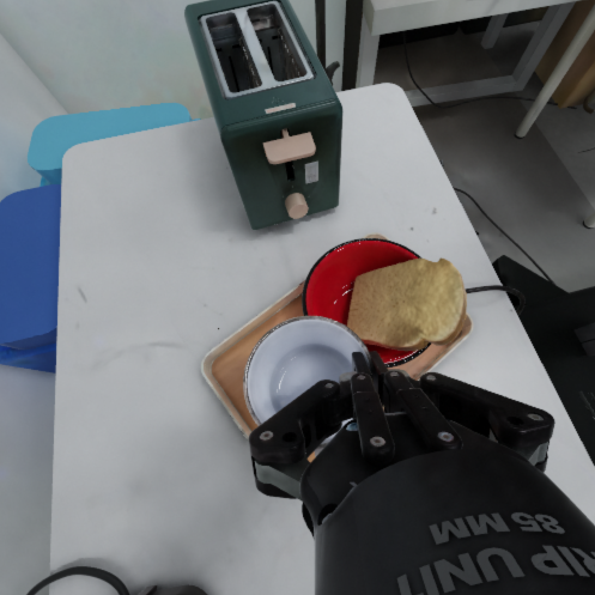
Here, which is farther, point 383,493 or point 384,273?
point 384,273

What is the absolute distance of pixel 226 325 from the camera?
1.279 ft

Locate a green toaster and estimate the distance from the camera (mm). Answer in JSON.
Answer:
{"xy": [240, 58], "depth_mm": 405}

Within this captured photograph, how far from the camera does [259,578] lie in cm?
27.1

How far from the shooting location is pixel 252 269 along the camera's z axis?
421 millimetres

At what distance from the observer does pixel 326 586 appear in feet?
0.189

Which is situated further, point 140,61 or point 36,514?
point 140,61

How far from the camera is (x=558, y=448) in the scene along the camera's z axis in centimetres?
28.8

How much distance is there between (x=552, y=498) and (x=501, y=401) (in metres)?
0.076

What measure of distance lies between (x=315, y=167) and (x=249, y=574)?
0.457m

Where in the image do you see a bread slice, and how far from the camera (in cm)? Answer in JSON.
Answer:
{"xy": [404, 291], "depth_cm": 30.9}

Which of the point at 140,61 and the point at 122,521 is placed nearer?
the point at 122,521

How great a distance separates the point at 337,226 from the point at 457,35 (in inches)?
67.17

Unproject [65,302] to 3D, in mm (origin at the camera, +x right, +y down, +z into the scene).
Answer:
(-320, 12, 427)

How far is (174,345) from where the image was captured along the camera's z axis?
385mm

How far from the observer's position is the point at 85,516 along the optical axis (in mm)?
313

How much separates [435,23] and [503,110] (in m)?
0.660

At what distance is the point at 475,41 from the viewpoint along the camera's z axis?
56.42 inches

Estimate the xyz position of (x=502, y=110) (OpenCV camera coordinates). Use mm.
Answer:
(888, -788, 1241)
